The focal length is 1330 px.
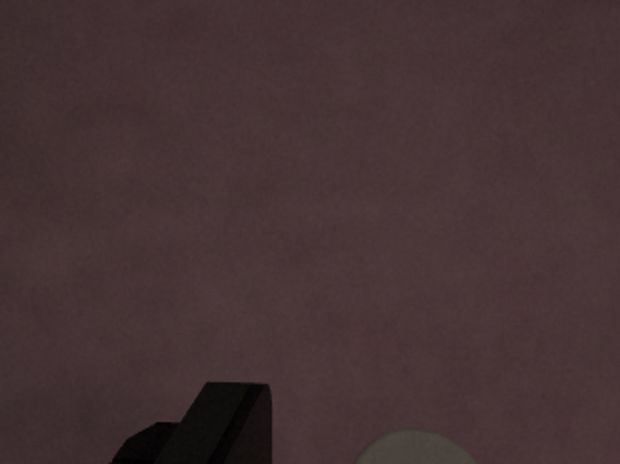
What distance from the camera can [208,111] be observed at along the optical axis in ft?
1.16

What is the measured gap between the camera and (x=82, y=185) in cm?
35.2

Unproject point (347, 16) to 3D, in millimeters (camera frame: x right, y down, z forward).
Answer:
(10, -58, 357)

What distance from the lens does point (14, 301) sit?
1.146 ft

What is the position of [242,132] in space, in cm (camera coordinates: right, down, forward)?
(-1.8, -2.6, 35.4)

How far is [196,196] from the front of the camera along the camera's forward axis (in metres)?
0.35

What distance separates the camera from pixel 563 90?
1.177ft

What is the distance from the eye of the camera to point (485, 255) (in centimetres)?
35.5

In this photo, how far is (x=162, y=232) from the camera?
0.35 meters

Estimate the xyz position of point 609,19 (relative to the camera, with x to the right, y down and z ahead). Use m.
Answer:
(0.083, -0.059, 0.360)

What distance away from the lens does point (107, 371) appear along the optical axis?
0.35m

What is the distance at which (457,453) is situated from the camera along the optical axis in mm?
181
